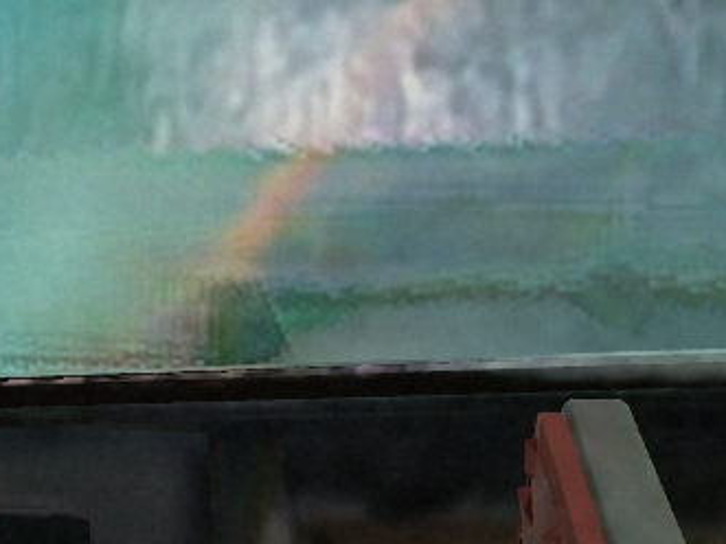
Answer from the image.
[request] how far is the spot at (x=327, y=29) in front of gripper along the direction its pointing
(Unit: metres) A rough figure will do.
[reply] about 0.13 m
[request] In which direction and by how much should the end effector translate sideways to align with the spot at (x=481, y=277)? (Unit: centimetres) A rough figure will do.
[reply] right 5 cm
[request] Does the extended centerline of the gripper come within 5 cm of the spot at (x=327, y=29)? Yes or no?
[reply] yes
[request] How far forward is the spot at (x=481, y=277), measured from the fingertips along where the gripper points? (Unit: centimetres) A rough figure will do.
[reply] about 11 cm
